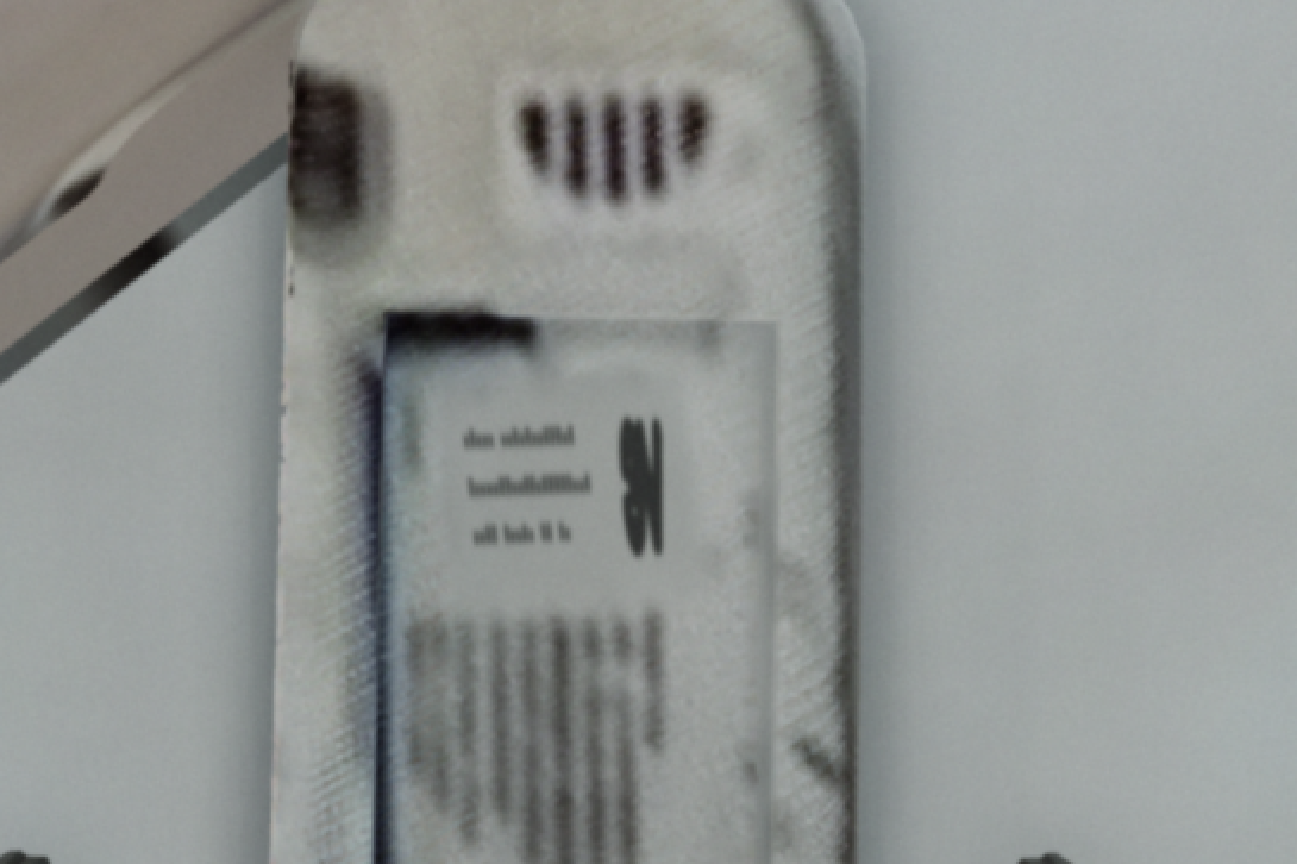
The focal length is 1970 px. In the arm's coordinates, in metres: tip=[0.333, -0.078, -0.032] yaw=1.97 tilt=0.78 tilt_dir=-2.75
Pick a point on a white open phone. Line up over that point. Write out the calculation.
White open phone: at (691, 124)
Where the gripper would land: (541, 768)
Error right in the image ≈ 0.013 m
Error up in the image ≈ 0.055 m
Image right, in the arm's axes = (cos(yaw), sin(yaw)) = (cos(1.97), sin(1.97)) = (-0.389, 0.921)
Image up, in the arm's axes = (-sin(yaw), cos(yaw)) = (-0.921, -0.389)
Move = error right · image right + error up · image up = 0.013 · (-0.389, 0.921) + 0.055 · (-0.921, -0.389) = (-0.056, -0.009) m
Target = tip + move = (0.333, -0.078) + (-0.056, -0.009) = (0.277, -0.087) m
Length of the move = √((-0.056)² + (-0.009)²) = 0.057 m
Lined up already (within 0.02 m)? 0.057 ≥ 0.02, so no
